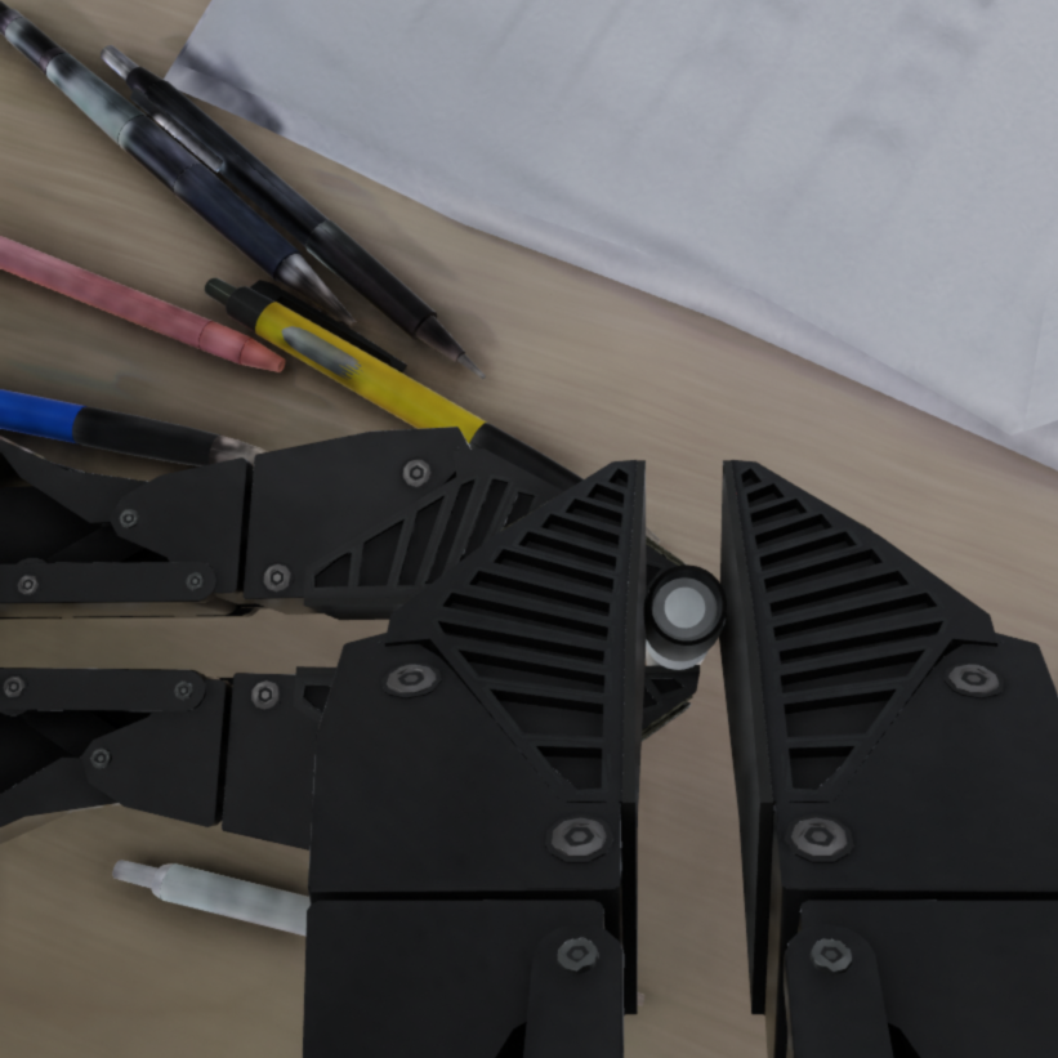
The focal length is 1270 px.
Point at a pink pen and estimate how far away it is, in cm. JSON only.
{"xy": [79, 286], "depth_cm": 35.9}
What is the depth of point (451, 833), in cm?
10.3
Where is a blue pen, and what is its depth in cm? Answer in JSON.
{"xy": [13, 413], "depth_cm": 34.7}
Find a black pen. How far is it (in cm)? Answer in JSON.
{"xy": [369, 280], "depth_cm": 35.8}
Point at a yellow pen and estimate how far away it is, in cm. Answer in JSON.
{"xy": [365, 373], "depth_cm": 35.0}
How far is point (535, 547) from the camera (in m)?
0.147
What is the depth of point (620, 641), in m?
0.128
